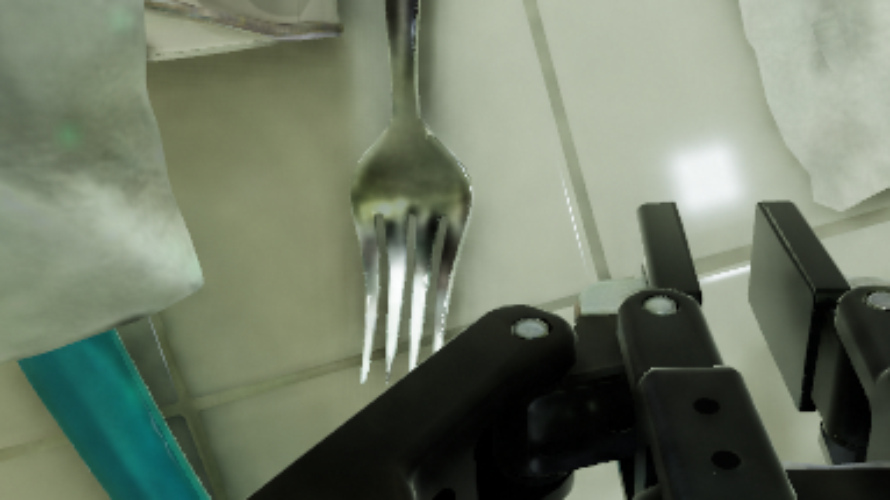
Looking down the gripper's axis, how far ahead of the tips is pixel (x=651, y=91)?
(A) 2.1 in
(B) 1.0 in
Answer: (A)
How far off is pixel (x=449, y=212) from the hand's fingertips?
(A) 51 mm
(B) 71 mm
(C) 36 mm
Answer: (B)
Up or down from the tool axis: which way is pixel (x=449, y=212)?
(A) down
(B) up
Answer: (A)
